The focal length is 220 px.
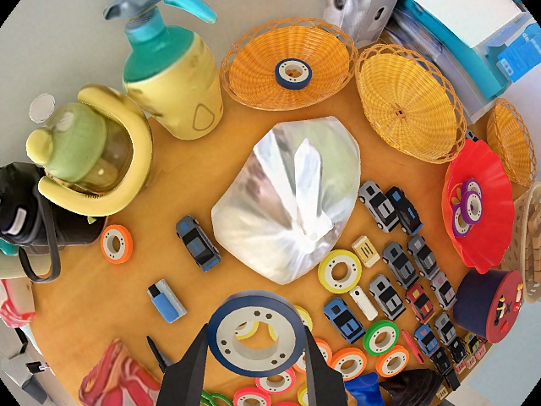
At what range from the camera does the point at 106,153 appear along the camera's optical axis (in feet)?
0.626

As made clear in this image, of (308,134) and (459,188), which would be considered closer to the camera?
(308,134)

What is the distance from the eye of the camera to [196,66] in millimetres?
163

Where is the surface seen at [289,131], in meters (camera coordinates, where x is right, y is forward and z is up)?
(0.022, 0.248, 0.083)

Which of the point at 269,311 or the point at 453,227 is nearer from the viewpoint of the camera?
the point at 269,311

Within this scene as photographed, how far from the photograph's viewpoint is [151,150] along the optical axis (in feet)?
0.635

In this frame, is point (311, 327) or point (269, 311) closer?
point (269, 311)

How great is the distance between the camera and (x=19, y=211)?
0.391 ft

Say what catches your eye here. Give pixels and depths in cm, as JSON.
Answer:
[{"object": "round tin", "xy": [475, 303], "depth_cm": 19.9}, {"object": "red wavy plate", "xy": [500, 219], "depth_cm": 23.0}, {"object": "toy car", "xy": [378, 205], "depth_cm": 24.4}, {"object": "navy tape roll", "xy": [256, 304], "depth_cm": 10.1}, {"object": "yellow spray bottle", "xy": [183, 77], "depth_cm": 16.0}, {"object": "orange tape roll", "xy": [111, 233], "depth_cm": 24.4}]

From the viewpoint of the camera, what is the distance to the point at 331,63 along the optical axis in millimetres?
274

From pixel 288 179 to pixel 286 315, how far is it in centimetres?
14.0

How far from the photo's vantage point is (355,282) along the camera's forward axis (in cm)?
24.1

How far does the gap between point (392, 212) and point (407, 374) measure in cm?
25.9

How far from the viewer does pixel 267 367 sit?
97mm

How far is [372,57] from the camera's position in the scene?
24.2cm

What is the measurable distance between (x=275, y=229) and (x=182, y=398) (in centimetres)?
15.9

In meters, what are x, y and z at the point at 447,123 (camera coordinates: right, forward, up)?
(0.269, 0.247, 0.120)

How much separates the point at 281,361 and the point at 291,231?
115mm
